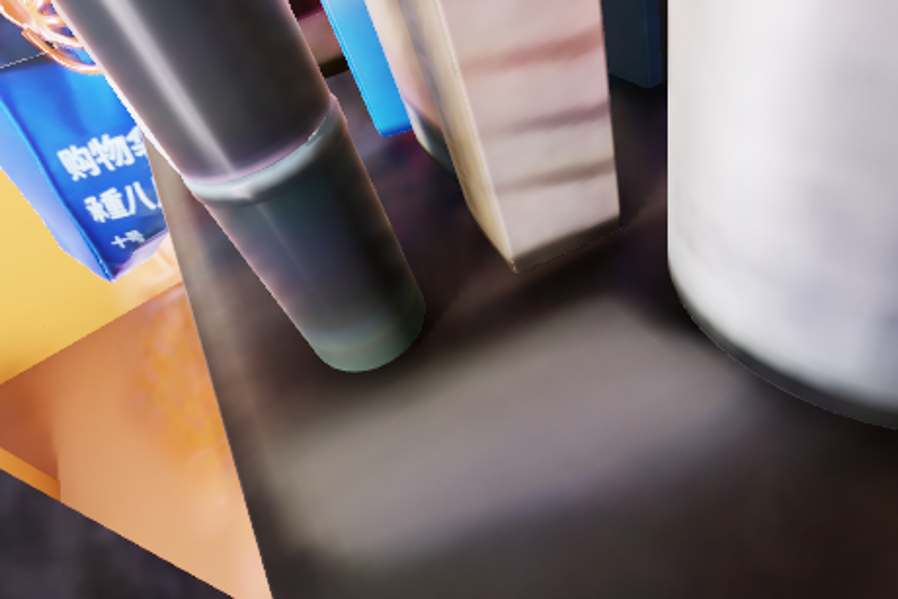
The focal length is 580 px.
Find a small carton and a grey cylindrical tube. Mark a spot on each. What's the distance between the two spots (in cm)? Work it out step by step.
Small carton: pixel (512, 41), depth: about 6.4 cm
Grey cylindrical tube: pixel (336, 278), depth: about 7.1 cm
Gap in the image plane: about 3.3 cm
Depth gap = 7.1 - 6.4 = 0.7 cm
Straight-line distance = sqrt(gap in the image plane^2 + depth gap^2) = sqrt(3.3^2 + 0.7^2) = 3.4 cm
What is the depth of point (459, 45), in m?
0.063
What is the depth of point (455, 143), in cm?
8.2
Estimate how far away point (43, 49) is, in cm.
49.6
